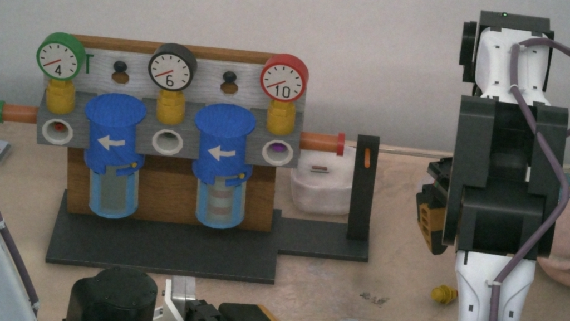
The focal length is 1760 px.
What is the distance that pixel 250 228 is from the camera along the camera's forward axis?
1972 mm

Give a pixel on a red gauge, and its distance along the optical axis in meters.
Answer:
[276, 82], 1.808 meters

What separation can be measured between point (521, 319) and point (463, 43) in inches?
14.85

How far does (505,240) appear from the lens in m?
1.447

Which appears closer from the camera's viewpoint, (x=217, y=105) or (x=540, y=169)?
(x=540, y=169)

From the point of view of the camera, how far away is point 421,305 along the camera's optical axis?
189.9cm

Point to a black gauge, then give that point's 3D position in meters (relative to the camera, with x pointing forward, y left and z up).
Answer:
(182,67), at (1.801, 0.105, 0.096)

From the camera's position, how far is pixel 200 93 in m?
1.869

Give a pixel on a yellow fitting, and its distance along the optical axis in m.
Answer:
(442,292), 1.891 m

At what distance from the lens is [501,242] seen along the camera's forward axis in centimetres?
144.9

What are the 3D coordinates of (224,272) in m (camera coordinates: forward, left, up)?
(1.906, 0.066, -0.122)

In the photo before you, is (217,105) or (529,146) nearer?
(529,146)

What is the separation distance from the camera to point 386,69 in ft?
7.048

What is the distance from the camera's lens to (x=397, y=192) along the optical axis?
6.788 ft

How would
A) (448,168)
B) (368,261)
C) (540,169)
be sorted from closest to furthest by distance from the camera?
1. (540,169)
2. (448,168)
3. (368,261)

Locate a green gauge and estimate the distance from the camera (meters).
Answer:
[65, 56], 1.804 meters

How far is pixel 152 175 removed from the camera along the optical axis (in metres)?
1.939

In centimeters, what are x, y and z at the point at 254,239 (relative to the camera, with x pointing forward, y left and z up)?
(196.0, 3.4, -8.8)

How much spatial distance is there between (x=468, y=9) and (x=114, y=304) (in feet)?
2.537

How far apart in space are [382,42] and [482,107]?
0.692 m

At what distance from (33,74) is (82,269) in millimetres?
391
